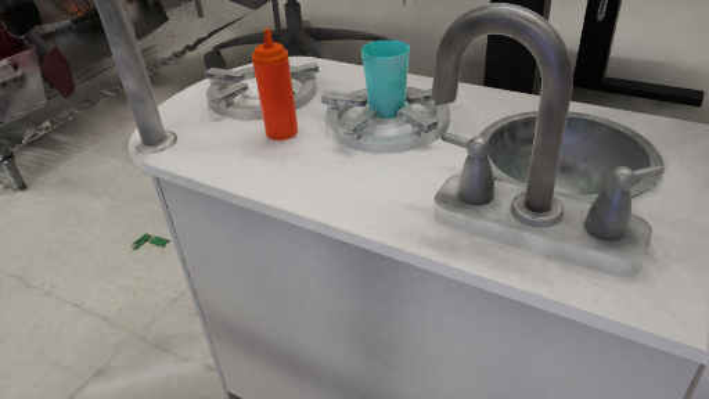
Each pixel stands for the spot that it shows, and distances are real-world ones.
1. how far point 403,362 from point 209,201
Around 9.5 in
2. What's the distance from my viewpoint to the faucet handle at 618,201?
Around 14.4 in
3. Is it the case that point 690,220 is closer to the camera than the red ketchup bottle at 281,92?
Yes
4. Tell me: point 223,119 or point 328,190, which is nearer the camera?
Point 328,190
